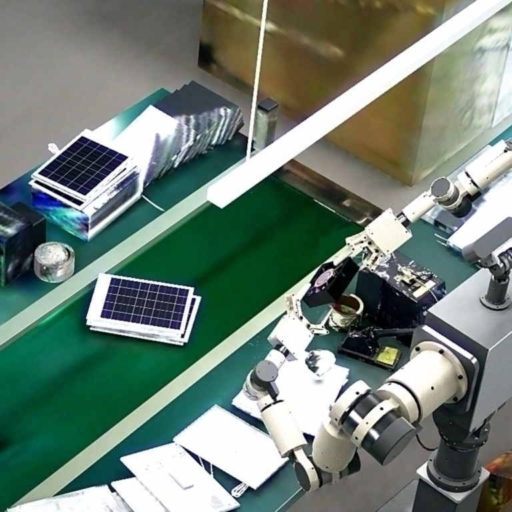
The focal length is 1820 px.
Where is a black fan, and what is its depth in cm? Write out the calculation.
Location: (321, 293)
Endpoints: (312, 307), (347, 256)
Apparent span = √((347 - 312)² + (307 - 256)²) = 62 px
Physical span ≈ 15.2 cm
Distance from the camera = focal length × physical span / apparent span = 1820 × 15.2 / 62 = 446.2 cm
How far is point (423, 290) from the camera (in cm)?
470.2
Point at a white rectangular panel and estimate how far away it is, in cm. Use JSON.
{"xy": [174, 491], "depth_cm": 428.4}
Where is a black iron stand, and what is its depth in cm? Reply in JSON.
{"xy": [356, 349], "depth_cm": 472.7}
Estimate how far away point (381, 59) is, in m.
6.275
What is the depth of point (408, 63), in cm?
394.8
